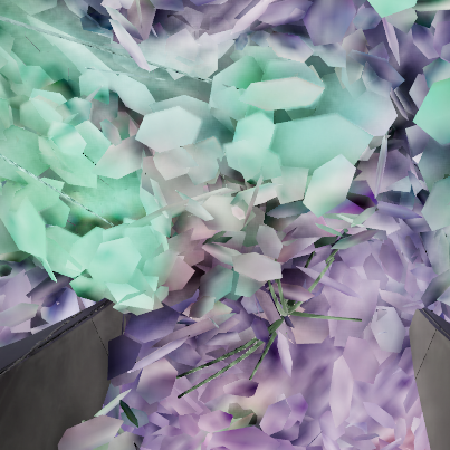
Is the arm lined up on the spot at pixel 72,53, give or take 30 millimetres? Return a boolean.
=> false
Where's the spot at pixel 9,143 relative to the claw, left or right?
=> left
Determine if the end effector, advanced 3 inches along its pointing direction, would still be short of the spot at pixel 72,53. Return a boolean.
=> false
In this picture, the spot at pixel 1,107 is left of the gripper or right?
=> left
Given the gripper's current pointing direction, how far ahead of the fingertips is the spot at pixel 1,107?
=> 2.5 centimetres
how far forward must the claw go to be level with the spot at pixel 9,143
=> 2.0 centimetres
